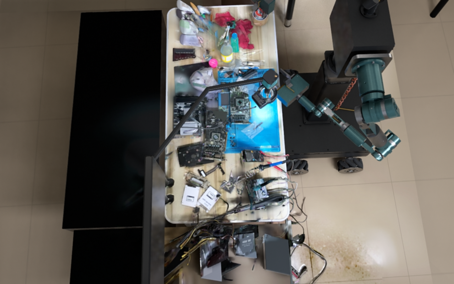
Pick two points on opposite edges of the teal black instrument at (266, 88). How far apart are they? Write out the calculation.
Real span ≈ 9.0 cm
Edges: (260, 85), (277, 95)
Span in pixels = √((277 - 260)² + (95 - 85)²) = 20 px
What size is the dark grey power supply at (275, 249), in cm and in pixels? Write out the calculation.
Real span ≈ 15.8 cm
Edges: (275, 236), (277, 272)
Span in pixels = √((277 - 275)² + (272 - 236)²) = 36 px
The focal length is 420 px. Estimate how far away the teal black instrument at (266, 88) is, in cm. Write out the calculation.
Distance = focal length × real span / span in pixels = 420 × 9.0 / 20 = 189.0 cm
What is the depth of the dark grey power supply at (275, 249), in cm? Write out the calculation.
Distance = focal length × real span / span in pixels = 420 × 15.8 / 36 = 184.3 cm
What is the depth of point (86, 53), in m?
2.286
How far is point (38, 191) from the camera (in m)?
2.775
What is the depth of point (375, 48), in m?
1.622
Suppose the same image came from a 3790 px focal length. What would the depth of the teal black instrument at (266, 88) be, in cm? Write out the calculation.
Distance = focal length × real span / span in pixels = 3790 × 9.0 / 20 = 1705.5 cm
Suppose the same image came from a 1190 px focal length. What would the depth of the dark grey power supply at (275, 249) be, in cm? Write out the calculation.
Distance = focal length × real span / span in pixels = 1190 × 15.8 / 36 = 522.3 cm
